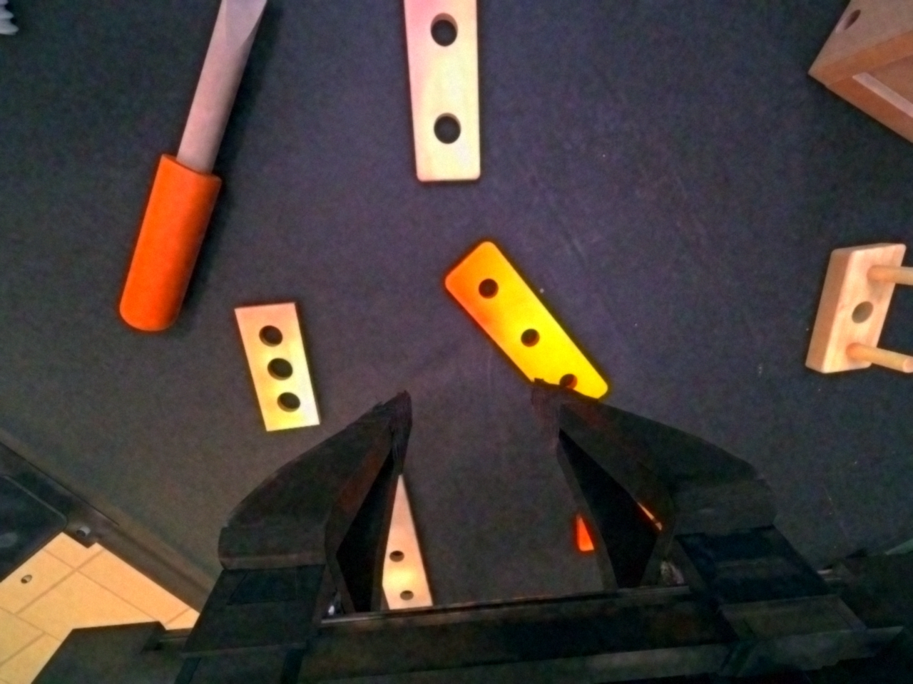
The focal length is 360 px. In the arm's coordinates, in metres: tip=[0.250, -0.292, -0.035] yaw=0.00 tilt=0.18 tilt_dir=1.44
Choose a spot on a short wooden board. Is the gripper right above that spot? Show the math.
Short wooden board: at (302, 375)
Going straight down, the gripper lands at: (459, 350)
Gap right in the image ≈ -0.085 m
Gap up in the image ≈ -0.005 m
Image right, in the arm's axes = (cos(yaw), sin(yaw)) = (cos(0.00), sin(0.00)) = (1.000, 0.000)
Image up, in the arm's axes = (-sin(yaw), cos(yaw)) = (0.000, 1.000)
Move = gap right × image right + gap up × image up = -0.085 × (1.000, 0.000) + (-0.005) × (0.000, 1.000) = (-0.085, -0.005) m
New position = tip + move = (0.250, -0.292) + (-0.085, -0.005) = (0.165, -0.297) m
Length of the move = √((-0.085)² + (-0.005)²) = 0.085 m
Lined up (within 0.02 m)? 0.085 ≥ 0.02, so no
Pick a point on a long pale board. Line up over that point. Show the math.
Long pale board: at (457, 77)
Going straight down, the gripper lands at: (459, 350)
Gap right in the image ≈ 0.006 m
Gap up in the image ≈ 0.125 m
Image right, in the arm's axes = (cos(yaw), sin(yaw)) = (cos(0.00), sin(0.00)) = (1.000, 0.000)
Image up, in the arm's axes = (-sin(yaw), cos(yaw)) = (0.000, 1.000)
Move = gap right × image right + gap up × image up = 0.006 × (1.000, 0.000) + 0.125 × (0.000, 1.000) = (0.006, 0.125) m
New position = tip + move = (0.250, -0.292) + (0.006, 0.125) = (0.256, -0.167) m
Length of the move = √(0.006² + 0.125²) = 0.125 m
Lined up before the move (within 0.02 m)? 0.125 ≥ 0.02, so no
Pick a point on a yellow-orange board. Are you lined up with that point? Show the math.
Yellow-orange board: at (556, 354)
Going straight down, the gripper lands at: (459, 350)
Gap right in the image ≈ 0.053 m
Gap up in the image ≈ -0.005 m
Image right, in the arm's axes = (cos(yaw), sin(yaw)) = (cos(0.00), sin(0.00)) = (1.000, 0.000)
Image up, in the arm's axes = (-sin(yaw), cos(yaw)) = (0.000, 1.000)
Move = gap right × image right + gap up × image up = 0.053 × (1.000, 0.000) + (-0.005) × (0.000, 1.000) = (0.053, -0.005) m
New position = tip + move = (0.250, -0.292) + (0.053, -0.005) = (0.303, -0.297) m
Length of the move = √(0.053² + (-0.005)²) = 0.053 m
Lined up (within 0.02 m)? 0.053 ≥ 0.02, so no
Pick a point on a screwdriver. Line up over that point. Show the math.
Screwdriver: at (182, 206)
Going straight down, the gripper lands at: (459, 350)
Gap right in the image ≈ -0.112 m
Gap up in the image ≈ 0.080 m
Image right, in the arm's axes = (cos(yaw), sin(yaw)) = (cos(0.00), sin(0.00)) = (1.000, 0.000)
Image up, in the arm's axes = (-sin(yaw), cos(yaw)) = (0.000, 1.000)
Move = gap right × image right + gap up × image up = -0.112 × (1.000, 0.000) + 0.080 × (0.000, 1.000) = (-0.112, 0.080) m
New position = tip + move = (0.250, -0.292) + (-0.112, 0.080) = (0.138, -0.212) m
Length of the move = √((-0.112)² + 0.080²) = 0.138 m
Lined up before the move (within 0.02 m)? 0.138 ≥ 0.02, so no
